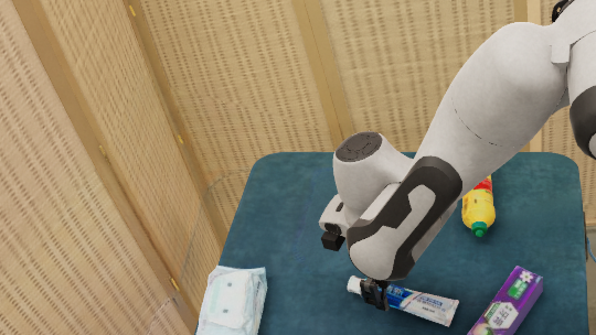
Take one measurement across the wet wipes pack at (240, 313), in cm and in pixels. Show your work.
Actual span ≈ 10.7 cm
Edges: (202, 306), (261, 317)
Span in the image = √((261 - 202)² + (317 - 306)²) = 60 px
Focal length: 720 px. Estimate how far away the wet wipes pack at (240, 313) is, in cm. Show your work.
Depth = focal length · actual span / span in the image = 720 · 10.7 / 60 = 128.4 cm
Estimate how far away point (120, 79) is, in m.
1.64
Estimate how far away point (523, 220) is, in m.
1.33
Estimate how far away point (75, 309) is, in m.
1.54
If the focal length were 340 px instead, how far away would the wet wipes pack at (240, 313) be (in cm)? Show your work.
Depth = focal length · actual span / span in the image = 340 · 10.7 / 60 = 60.6 cm
